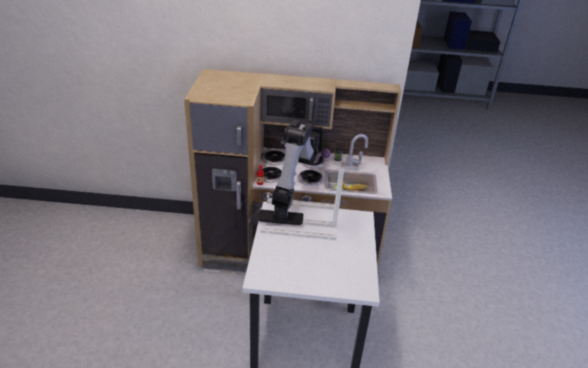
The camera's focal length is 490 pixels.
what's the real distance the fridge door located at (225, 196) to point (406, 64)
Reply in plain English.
Roughly 1.15 m in a straight line.
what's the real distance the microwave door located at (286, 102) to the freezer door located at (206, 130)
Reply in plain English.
Roughly 0.43 m in a straight line.
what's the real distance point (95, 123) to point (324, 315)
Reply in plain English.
Roughly 1.70 m in a straight line.
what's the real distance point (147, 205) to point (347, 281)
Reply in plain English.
Roughly 1.72 m in a straight line.
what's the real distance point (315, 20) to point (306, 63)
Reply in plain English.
Roughly 0.22 m in a straight line.
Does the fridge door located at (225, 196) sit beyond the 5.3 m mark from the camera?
no
